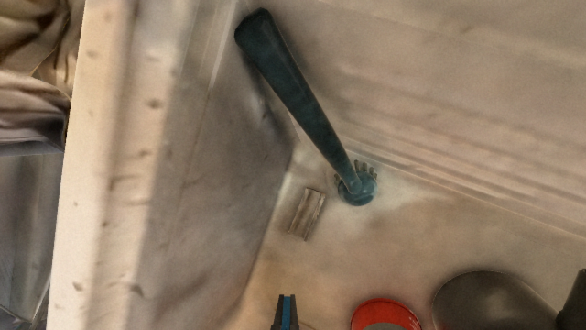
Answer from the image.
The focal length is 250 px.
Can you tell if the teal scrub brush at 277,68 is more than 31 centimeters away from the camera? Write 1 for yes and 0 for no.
0
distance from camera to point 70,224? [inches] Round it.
I'd say 6 inches.
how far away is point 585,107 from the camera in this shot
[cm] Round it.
12 centimeters or so.
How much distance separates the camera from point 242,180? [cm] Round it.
It's roughly 23 centimeters from the lens.
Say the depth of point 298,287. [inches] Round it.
16 inches, roughly.
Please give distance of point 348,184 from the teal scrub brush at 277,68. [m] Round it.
Best guess: 0.18 meters.
